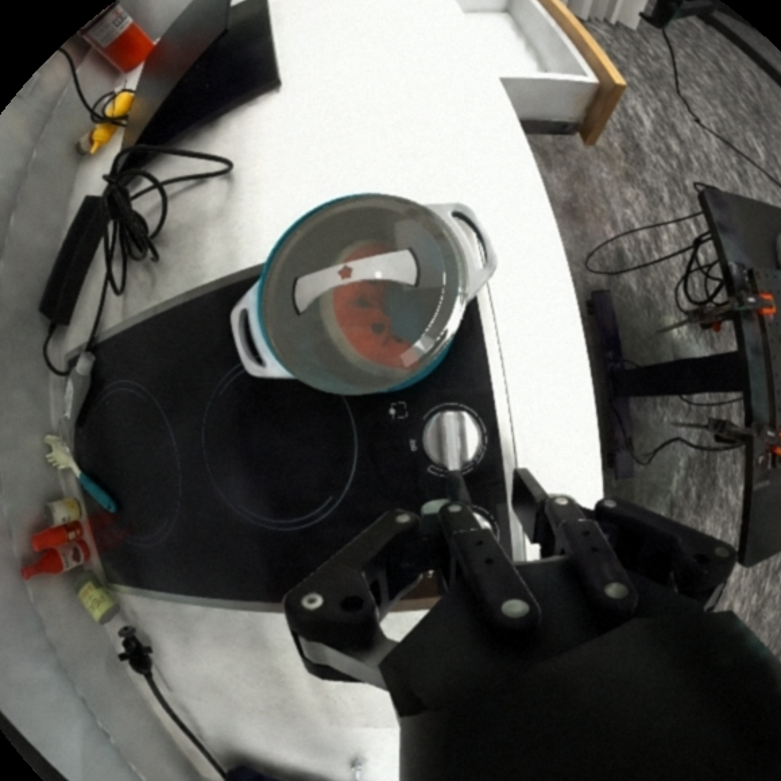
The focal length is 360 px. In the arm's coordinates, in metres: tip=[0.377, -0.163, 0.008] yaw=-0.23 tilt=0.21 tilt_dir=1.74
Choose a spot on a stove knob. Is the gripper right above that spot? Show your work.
Stove knob: pixel (452, 428)
Spot straight below the gripper: (473, 460)
Error right in the image ≈ -0.015 m
Error up in the image ≈ 0.025 m
Image right, in the arm's axes = (cos(yaw), sin(yaw)) = (cos(-0.23), sin(-0.23)) = (0.974, -0.228)
Image up, in the arm's axes = (-sin(yaw), cos(yaw)) = (0.228, 0.974)
Move = error right × image right + error up × image up = -0.015 × (0.974, -0.228) + 0.025 × (0.228, 0.974) = (-0.009, 0.028) m
Target = tip + move = (0.377, -0.163) + (-0.009, 0.028) = (0.368, -0.135) m
Distance to move = √((-0.009)² + 0.028²) = 0.029 m
Lined up (within 0.02 m)? 0.029 ≥ 0.02, so no
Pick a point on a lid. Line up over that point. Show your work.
Lid: pixel (382, 270)
Spot straight below the gripper: (473, 460)
Error right in the image ≈ -0.046 m
Error up in the image ≈ 0.104 m
Image right, in the arm's axes = (cos(yaw), sin(yaw)) = (cos(-0.23), sin(-0.23)) = (0.974, -0.228)
Image up, in the arm's axes = (-sin(yaw), cos(yaw)) = (0.228, 0.974)
Move = error right × image right + error up × image up = -0.046 × (0.974, -0.228) + 0.104 × (0.228, 0.974) = (-0.021, 0.112) m
Target = tip + move = (0.377, -0.163) + (-0.021, 0.112) = (0.356, -0.051) m
Distance to move = √((-0.021)² + 0.112²) = 0.114 m
Already lined up (within 0.02 m)? 0.114 ≥ 0.02, so no
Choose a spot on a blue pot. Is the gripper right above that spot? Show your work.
Blue pot: pixel (261, 341)
Spot straight below the gripper: (473, 460)
Error right in the image ≈ -0.117 m
Error up in the image ≈ 0.079 m
Image right, in the arm's axes = (cos(yaw), sin(yaw)) = (cos(-0.23), sin(-0.23)) = (0.974, -0.228)
Image up, in the arm's axes = (-sin(yaw), cos(yaw)) = (0.228, 0.974)
Move = error right × image right + error up × image up = -0.117 × (0.974, -0.228) + 0.079 × (0.228, 0.974) = (-0.096, 0.104) m
Target = tip + move = (0.377, -0.163) + (-0.096, 0.104) = (0.281, -0.059) m
Distance to move = √((-0.096)² + 0.104²) = 0.142 m
Lined up (within 0.02 m)? 0.142 ≥ 0.02, so no
